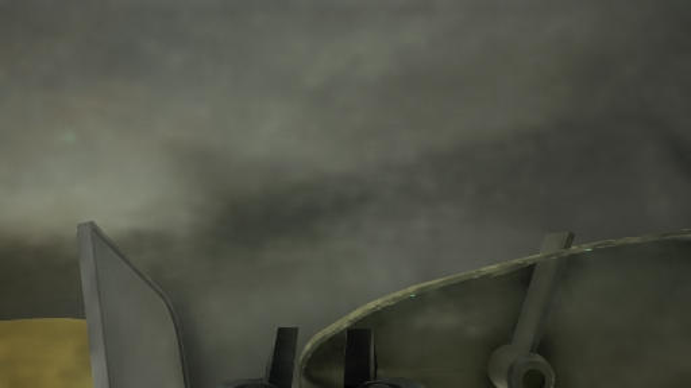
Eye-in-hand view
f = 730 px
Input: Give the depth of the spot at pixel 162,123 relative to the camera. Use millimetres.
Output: About 223 mm
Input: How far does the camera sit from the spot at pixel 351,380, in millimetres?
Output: About 167 mm
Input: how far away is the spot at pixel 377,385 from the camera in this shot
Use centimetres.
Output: About 15.8 cm
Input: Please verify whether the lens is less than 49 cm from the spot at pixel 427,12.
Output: Yes
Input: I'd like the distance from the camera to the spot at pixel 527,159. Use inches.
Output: About 11.4 in
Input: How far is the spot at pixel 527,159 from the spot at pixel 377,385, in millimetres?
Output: About 158 mm
